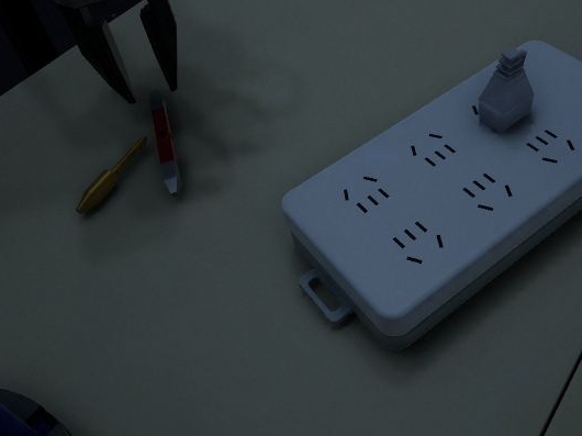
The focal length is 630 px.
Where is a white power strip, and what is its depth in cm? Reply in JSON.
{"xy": [460, 182], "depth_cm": 28.9}
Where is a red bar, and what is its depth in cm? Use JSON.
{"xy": [168, 178], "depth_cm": 34.7}
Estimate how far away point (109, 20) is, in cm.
195.3
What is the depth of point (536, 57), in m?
0.34
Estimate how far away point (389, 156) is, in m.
0.31
